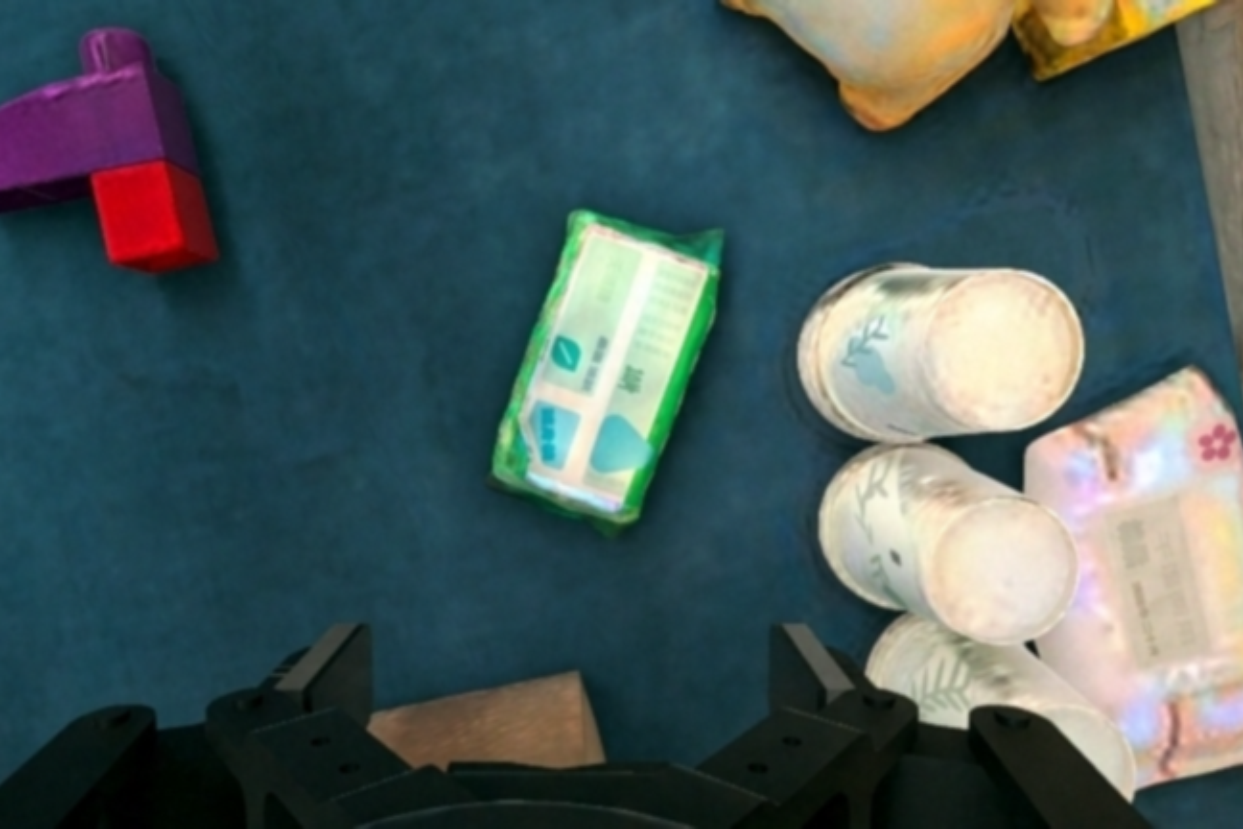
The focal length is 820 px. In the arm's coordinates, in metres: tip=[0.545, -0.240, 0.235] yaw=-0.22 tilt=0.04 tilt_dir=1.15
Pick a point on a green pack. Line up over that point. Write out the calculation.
Green pack: pixel (601, 357)
Going straight down, the gripper lands at: (579, 516)
Offset right in the picture ≈ 0.010 m
Offset up in the picture ≈ 0.072 m
Picture right, in the arm's axes = (cos(yaw), sin(yaw)) = (cos(-0.22), sin(-0.22)) = (0.976, -0.218)
Picture up, in the arm's axes = (-sin(yaw), cos(yaw)) = (0.218, 0.976)
Move = offset right * picture right + offset up * picture up = 0.010 * (0.976, -0.218) + 0.072 * (0.218, 0.976) = (0.025, 0.068) m
Goal = tip + move = (0.545, -0.240) + (0.025, 0.068) = (0.570, -0.172) m
Length of the move = sqrt(0.025^2 + 0.068^2) = 0.072 m
Lined up before moving (within 0.02 m)? 0.072 >= 0.02, so no
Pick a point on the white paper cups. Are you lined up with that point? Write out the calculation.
White paper cups: pixel (1019, 588)
Going straight down, the gripper lands at: (579, 516)
Offset right in the picture ≈ 0.155 m
Offset up in the picture ≈ -0.011 m
Picture right, in the arm's axes = (cos(yaw), sin(yaw)) = (cos(-0.22), sin(-0.22)) = (0.976, -0.218)
Picture up, in the arm's axes = (-sin(yaw), cos(yaw)) = (0.218, 0.976)
Move = offset right * picture right + offset up * picture up = 0.155 * (0.976, -0.218) + (-0.011) * (0.218, 0.976) = (0.149, -0.045) m
Goal = tip + move = (0.545, -0.240) + (0.149, -0.045) = (0.694, -0.285) m
Length of the move = sqrt(0.149^2 + (-0.045)^2) = 0.156 m
Lined up (within 0.02 m)? 0.156 >= 0.02, so no
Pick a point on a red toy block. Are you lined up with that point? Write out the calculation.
Red toy block: pixel (146, 215)
Going straight down, the gripper lands at: (579, 516)
Offset right in the picture ≈ -0.176 m
Offset up in the picture ≈ 0.130 m
Picture right, in the arm's axes = (cos(yaw), sin(yaw)) = (cos(-0.22), sin(-0.22)) = (0.976, -0.218)
Picture up, in the arm's axes = (-sin(yaw), cos(yaw)) = (0.218, 0.976)
Move = offset right * picture right + offset up * picture up = -0.176 * (0.976, -0.218) + 0.130 * (0.218, 0.976) = (-0.143, 0.165) m
Goal = tip + move = (0.545, -0.240) + (-0.143, 0.165) = (0.402, -0.075) m
Length of the move = sqrt((-0.143)^2 + 0.165^2) = 0.218 m
Lined up (within 0.02 m)? 0.218 >= 0.02, so no
